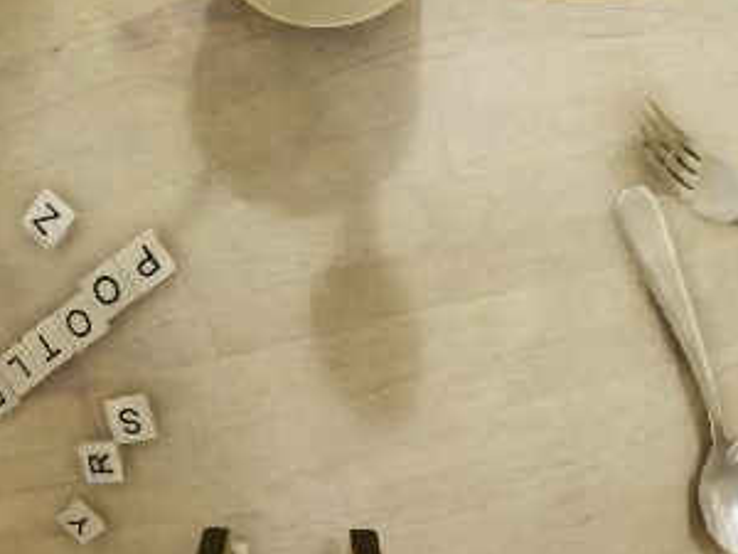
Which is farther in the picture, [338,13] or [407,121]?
[407,121]

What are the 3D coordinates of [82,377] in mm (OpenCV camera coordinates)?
(-119, 41, 210)

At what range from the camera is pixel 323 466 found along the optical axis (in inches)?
8.78

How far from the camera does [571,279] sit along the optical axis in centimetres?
22.0

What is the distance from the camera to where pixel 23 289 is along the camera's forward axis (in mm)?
203

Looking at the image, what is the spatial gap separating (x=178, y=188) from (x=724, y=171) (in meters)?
0.231

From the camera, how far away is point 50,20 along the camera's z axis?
189mm

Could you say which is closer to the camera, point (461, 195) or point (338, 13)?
point (338, 13)

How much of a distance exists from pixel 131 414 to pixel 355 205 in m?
0.122

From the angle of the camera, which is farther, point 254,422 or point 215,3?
point 254,422

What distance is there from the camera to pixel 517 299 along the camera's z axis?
8.63 inches

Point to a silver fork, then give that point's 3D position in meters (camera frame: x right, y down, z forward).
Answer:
(714, 195), at (0.153, -0.038, 0.217)

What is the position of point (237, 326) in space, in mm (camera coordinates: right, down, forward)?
(-51, 19, 213)

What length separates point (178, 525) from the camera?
8.76 inches

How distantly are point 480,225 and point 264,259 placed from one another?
8.4 centimetres

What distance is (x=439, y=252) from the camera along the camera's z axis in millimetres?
214

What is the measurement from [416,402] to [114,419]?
124mm

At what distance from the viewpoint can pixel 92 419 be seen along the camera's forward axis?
8.39 inches
